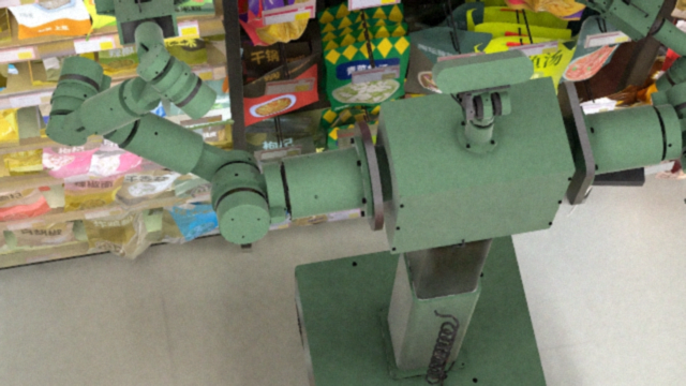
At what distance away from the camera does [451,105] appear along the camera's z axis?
2639mm

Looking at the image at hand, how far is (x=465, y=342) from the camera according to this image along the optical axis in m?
3.760

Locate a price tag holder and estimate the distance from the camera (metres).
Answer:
(304, 12), 2.933 metres

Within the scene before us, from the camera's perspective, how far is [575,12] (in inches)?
126.90

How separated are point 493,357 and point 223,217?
131.9 cm

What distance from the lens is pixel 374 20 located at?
3327 millimetres

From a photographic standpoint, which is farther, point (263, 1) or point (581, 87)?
point (581, 87)

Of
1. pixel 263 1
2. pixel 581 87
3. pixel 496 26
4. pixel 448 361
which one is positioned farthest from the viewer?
pixel 581 87

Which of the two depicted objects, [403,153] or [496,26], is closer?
[403,153]

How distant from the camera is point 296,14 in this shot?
293.3cm

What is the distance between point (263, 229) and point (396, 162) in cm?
25.3

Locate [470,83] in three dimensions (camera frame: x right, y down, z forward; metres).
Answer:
(0.200, -0.173, 2.471)

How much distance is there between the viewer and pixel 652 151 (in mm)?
2703

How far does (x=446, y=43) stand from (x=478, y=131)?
82.4 cm

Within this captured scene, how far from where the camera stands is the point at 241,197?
8.573ft

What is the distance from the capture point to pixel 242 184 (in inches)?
103.88

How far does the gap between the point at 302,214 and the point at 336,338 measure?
1.130 m

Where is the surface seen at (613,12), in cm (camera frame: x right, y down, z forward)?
(53.1, -35.4, 307.7)
